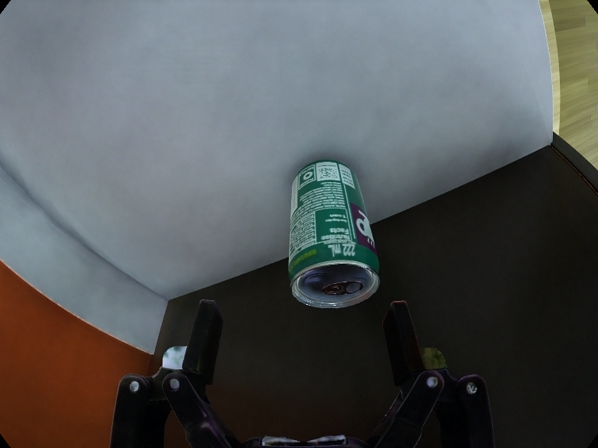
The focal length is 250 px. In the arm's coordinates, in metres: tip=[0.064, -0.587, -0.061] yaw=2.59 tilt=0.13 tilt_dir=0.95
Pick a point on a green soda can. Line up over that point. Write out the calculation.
Green soda can: at (324, 187)
Spot straight below the gripper: (303, 271)
Gap right in the image ≈ 0.014 m
Gap up in the image ≈ 0.013 m
Image right, in the arm's axes = (cos(yaw), sin(yaw)) = (cos(2.59), sin(2.59)) = (-0.852, 0.524)
Image up, in the arm's axes = (-sin(yaw), cos(yaw)) = (-0.524, -0.852)
Move = gap right * image right + gap up * image up = 0.014 * (-0.852, 0.524) + 0.013 * (-0.524, -0.852) = (-0.019, -0.004) m
New position = tip + move = (0.064, -0.587) + (-0.019, -0.004) = (0.045, -0.591) m
Length of the move = sqrt((-0.019)^2 + (-0.004)^2) = 0.019 m
Lined up before the move (within 0.02 m)? 0.019 < 0.02, so yes
